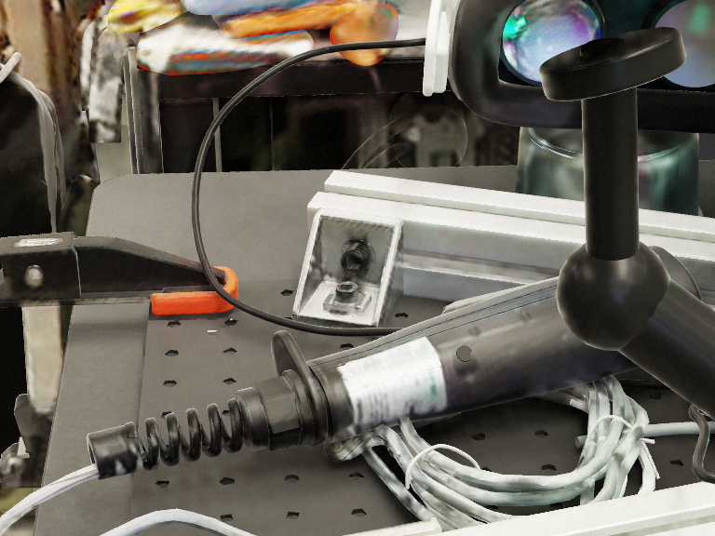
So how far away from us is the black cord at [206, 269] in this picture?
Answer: Around 956 millimeters.
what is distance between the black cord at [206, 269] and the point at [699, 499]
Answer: Somewhere around 286 millimeters.
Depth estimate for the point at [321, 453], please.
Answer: The camera is 859 millimeters from the point at [321, 453].
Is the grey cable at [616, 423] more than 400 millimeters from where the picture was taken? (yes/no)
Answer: Yes.
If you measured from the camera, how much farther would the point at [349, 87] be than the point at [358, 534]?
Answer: The gap is 1192 millimeters.
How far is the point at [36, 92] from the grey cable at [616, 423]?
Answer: About 1353 millimeters apart.
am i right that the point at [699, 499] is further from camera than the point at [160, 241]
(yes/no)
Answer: No.
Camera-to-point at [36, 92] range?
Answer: The camera is 2093 millimeters from the point at [36, 92].
